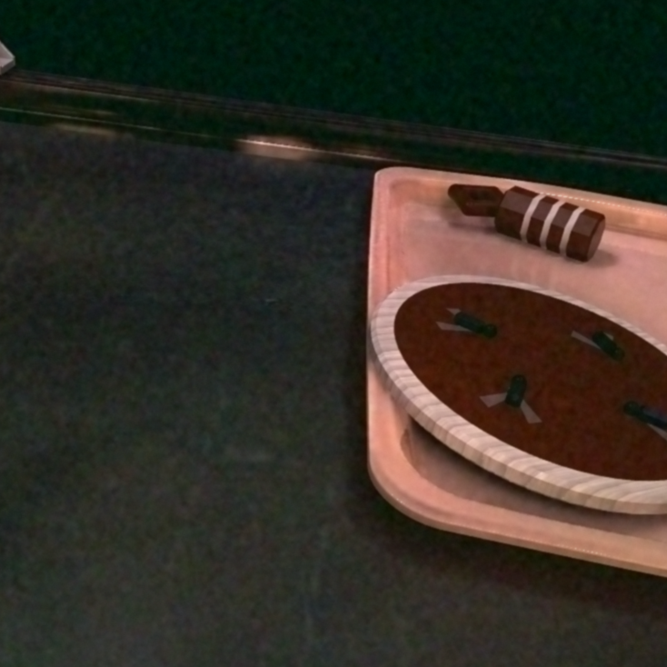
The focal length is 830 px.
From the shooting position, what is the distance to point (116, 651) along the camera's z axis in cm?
14.4

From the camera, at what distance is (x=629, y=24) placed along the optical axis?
1.219 feet

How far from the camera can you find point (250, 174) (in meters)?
0.354

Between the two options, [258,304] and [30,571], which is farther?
[258,304]

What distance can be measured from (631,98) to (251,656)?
33.2 cm

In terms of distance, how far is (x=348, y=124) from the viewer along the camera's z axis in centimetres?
37.1

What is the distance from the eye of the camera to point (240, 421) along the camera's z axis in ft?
0.671

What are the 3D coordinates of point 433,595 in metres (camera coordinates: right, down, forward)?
(0.020, 0.052, 0.164)

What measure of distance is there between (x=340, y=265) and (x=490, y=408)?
10.6cm

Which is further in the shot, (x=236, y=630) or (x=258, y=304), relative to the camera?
(x=258, y=304)

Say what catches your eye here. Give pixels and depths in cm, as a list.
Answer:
- disc (438, 345): 21.7 cm
- brown striped cylinder (577, 243): 30.6 cm

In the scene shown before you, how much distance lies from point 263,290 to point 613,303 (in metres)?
0.120

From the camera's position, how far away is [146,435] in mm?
195

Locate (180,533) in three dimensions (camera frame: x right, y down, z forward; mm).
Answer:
(-31, 41, 169)

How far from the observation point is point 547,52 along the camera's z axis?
0.378 metres

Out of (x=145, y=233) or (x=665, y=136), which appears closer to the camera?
(x=145, y=233)

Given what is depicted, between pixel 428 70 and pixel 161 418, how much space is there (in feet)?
0.805

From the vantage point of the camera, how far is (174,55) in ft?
1.251
